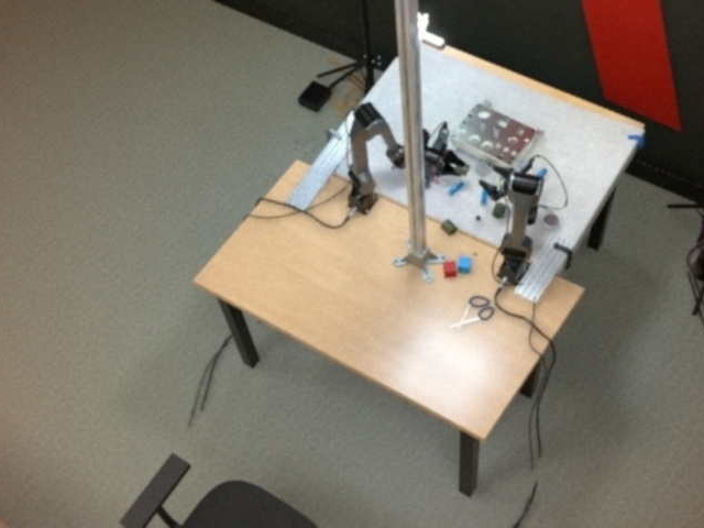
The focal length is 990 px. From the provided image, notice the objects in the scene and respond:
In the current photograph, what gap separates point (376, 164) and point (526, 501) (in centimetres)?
133.7

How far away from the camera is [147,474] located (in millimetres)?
3768

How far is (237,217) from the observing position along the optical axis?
436.3cm

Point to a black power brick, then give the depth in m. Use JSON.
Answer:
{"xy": [316, 98], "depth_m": 4.616}

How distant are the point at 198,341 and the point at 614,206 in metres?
1.850

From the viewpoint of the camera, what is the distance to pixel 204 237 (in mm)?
4322

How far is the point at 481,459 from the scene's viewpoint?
3.690 m

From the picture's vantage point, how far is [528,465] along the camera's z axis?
3662 millimetres

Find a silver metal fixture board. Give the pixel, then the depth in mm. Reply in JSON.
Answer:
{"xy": [474, 131], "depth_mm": 3479}

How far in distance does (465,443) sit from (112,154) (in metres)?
2.333

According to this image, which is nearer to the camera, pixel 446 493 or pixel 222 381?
pixel 446 493

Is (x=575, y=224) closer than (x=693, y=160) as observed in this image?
Yes

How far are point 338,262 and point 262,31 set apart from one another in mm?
2035

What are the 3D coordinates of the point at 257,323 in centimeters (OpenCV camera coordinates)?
(-38.9, 24.8, 407.2)

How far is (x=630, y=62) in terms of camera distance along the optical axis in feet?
12.441

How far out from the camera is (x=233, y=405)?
388.9 centimetres

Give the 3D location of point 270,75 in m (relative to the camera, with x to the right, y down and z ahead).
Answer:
(-0.399, -0.917, 4.786)

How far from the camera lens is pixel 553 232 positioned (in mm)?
3308
